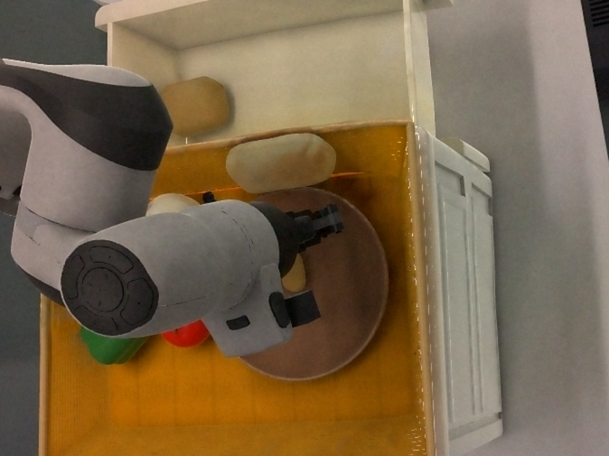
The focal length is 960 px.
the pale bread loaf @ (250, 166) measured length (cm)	11.3
